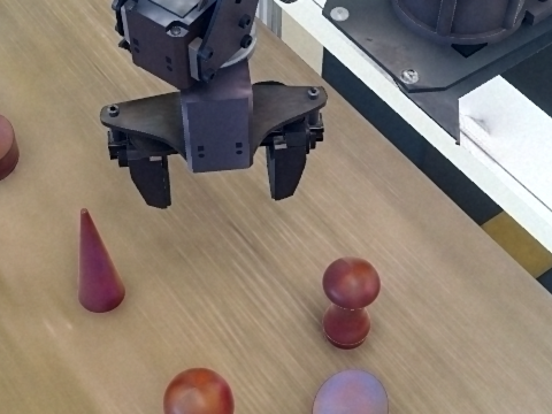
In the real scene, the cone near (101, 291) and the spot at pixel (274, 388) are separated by 10.2 centimetres, point to point.
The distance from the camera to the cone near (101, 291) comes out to 55.1 centimetres.
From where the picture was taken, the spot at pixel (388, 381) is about 54.3 centimetres away.
